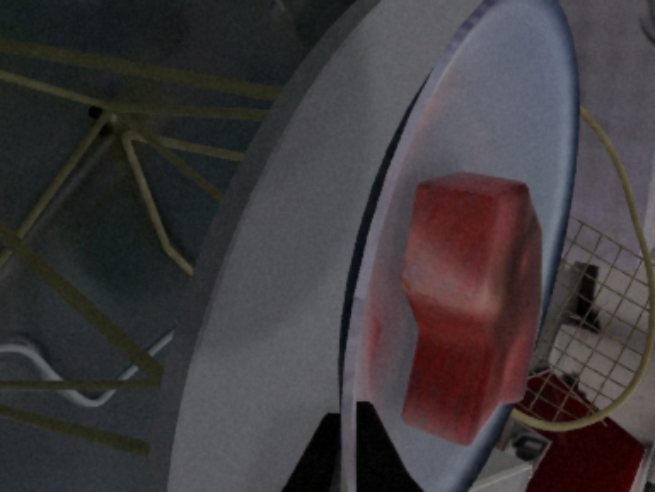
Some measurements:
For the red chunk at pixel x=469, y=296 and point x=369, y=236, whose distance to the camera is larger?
the red chunk at pixel x=469, y=296
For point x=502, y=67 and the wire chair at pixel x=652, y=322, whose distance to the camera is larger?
the wire chair at pixel x=652, y=322
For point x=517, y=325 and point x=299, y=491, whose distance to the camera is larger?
point x=517, y=325
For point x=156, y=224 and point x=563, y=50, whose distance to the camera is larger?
point x=156, y=224
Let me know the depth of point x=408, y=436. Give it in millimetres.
201 mm
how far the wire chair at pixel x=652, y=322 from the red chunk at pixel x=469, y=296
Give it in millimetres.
1064 mm
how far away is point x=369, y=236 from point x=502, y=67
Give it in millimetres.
91 mm
